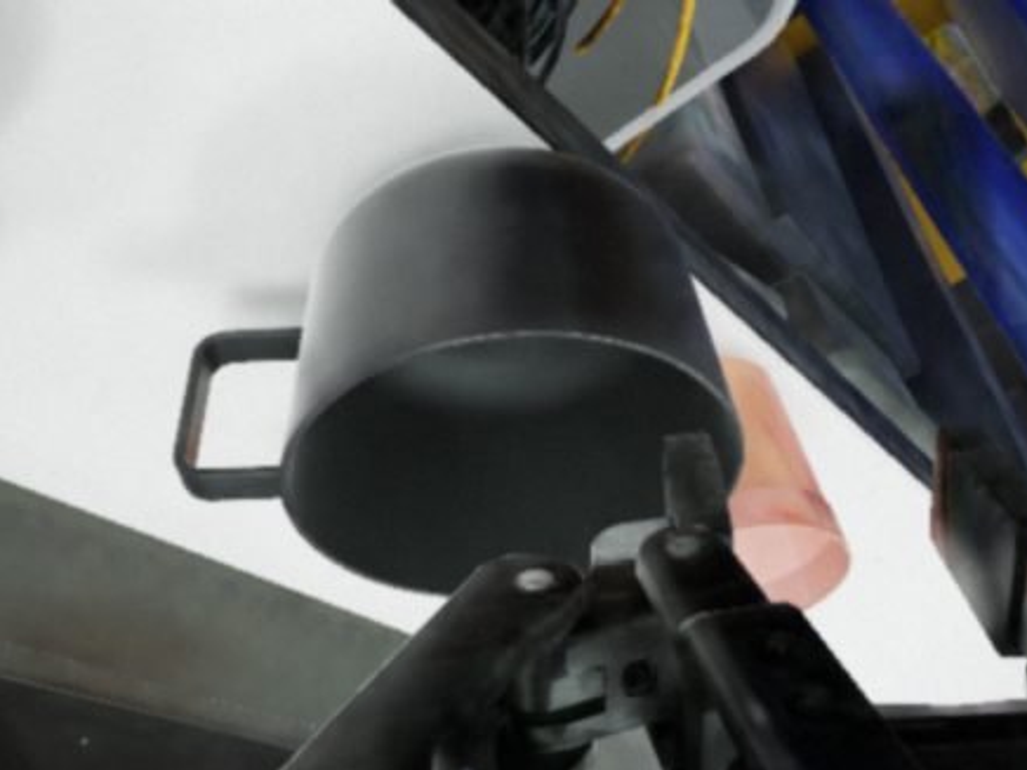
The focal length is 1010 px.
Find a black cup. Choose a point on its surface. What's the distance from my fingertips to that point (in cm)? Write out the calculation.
Where the fingertips would meet: pixel (815, 479), depth ≈ 17.3 cm
Black cup: pixel (545, 410), depth ≈ 36.7 cm
Forward = object depth − fingertip depth = 36.7 − 17.3 = 19.4 cm
Right of the fingertips ≈ -6.4 cm
Down from the fingertips ≈ -1.4 cm
Distance = √(forward² + right² + down²) = √(19.4² + (-6.4)² + (-1.4)²) = 20.5 cm
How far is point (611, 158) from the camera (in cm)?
33.4
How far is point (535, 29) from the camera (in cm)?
58.5
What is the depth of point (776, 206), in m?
0.784
